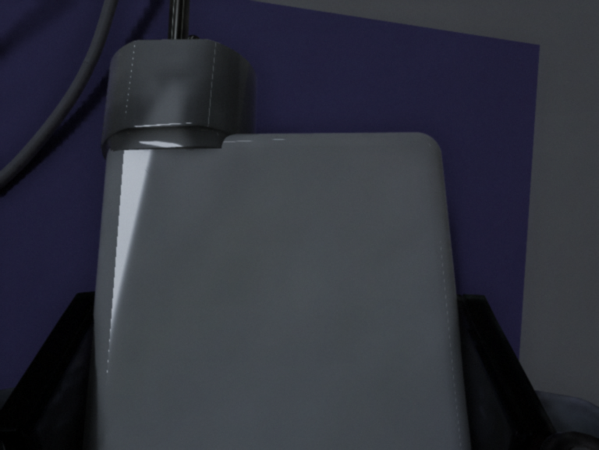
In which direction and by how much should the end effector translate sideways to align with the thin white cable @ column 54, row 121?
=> 6.6 cm to the left.
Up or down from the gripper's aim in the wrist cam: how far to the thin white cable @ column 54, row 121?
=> 3.1 cm up.
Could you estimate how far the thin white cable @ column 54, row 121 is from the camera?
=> 15.3 cm.
